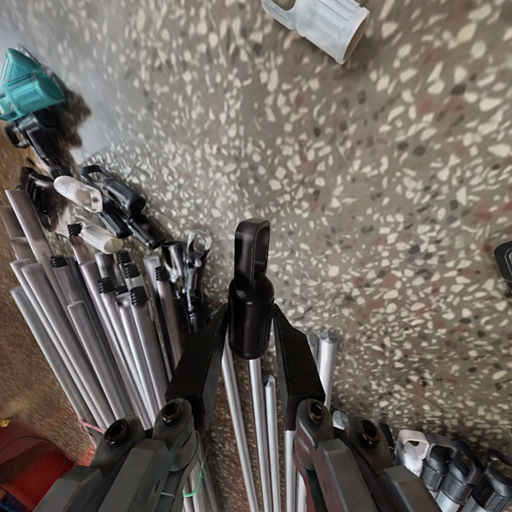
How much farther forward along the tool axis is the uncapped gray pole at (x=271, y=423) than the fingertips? 76 millimeters.
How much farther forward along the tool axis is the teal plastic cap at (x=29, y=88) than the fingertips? 169 millimeters.
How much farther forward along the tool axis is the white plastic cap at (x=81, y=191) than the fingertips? 145 millimeters.
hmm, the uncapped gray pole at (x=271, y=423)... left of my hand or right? Right.
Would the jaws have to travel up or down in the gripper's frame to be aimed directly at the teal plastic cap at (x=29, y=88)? Up.
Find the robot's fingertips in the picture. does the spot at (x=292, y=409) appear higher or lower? Lower.
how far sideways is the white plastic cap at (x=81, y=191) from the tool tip Left by 219 millimeters.
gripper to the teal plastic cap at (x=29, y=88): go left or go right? Left.
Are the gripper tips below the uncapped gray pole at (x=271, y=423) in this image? No.
